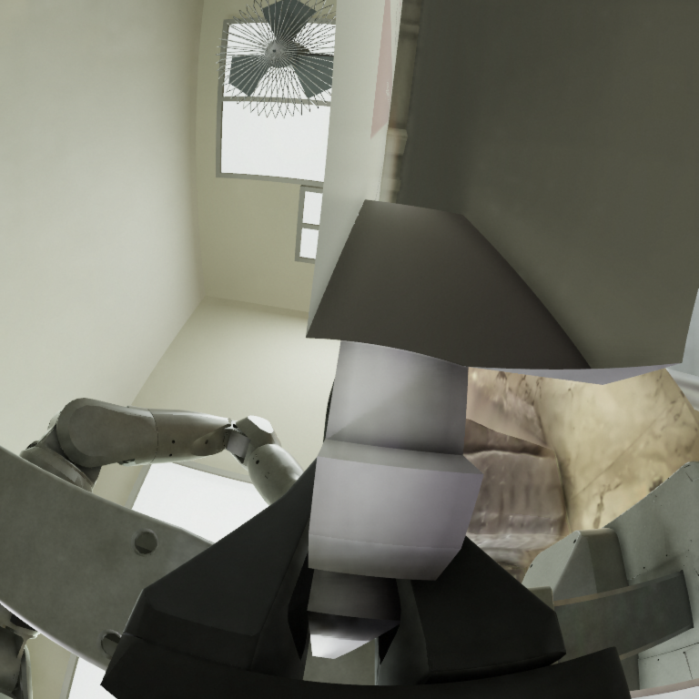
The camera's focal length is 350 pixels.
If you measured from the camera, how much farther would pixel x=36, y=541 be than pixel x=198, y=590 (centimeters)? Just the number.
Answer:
20.2
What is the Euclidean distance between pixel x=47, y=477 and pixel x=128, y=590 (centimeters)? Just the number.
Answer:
18.0
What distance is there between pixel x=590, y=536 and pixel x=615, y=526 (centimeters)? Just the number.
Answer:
9.1
